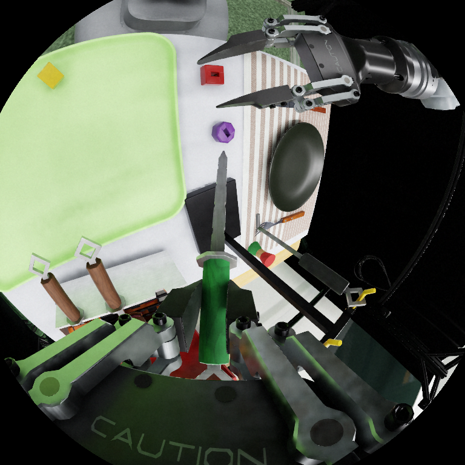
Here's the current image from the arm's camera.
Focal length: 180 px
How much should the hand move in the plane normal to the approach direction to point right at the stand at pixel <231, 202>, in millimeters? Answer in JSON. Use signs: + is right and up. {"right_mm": 10, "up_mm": 63}
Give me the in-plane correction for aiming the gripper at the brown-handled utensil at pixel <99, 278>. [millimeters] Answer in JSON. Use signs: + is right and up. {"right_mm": -123, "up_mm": -14}
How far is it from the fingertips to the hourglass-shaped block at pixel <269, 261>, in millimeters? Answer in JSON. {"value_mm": 285}
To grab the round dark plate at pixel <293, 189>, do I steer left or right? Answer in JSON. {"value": "right"}
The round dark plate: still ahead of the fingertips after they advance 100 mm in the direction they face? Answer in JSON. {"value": true}
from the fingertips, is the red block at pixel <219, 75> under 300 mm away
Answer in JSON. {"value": true}
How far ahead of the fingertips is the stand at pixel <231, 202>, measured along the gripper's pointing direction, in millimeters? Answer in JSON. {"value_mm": 187}
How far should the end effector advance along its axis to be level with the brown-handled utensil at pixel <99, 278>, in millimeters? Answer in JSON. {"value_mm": 18}
